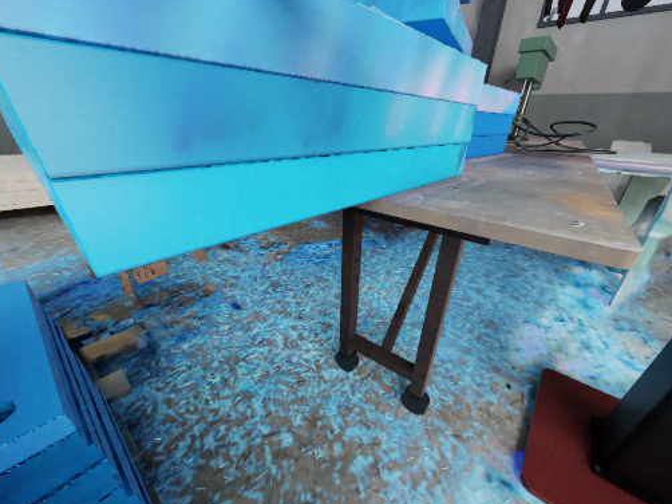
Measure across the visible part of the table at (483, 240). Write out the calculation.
Actual span ≈ 72.1 cm
Endpoints: (340, 341), (594, 163)
Apparent span = √((594 - 340)² + (341 - 163)²) = 310 px
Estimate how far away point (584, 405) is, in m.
0.848
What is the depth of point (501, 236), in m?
0.156
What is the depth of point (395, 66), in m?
0.156
